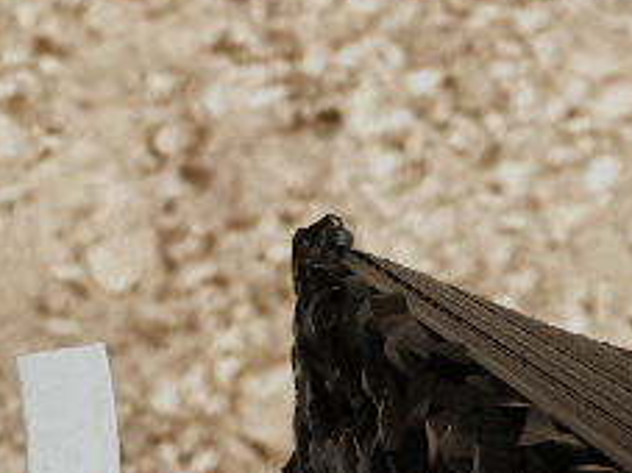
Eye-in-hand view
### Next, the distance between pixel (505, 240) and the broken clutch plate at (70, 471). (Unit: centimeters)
around 7.6 centimeters

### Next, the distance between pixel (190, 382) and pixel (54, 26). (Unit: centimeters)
around 5.1 centimeters

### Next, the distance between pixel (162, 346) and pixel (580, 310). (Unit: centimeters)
around 5.6 centimeters

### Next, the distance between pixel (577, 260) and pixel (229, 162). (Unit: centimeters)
around 4.8 centimeters

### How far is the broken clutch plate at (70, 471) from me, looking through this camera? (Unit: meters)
around 0.123 meters

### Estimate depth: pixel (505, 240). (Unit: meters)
around 0.177 meters

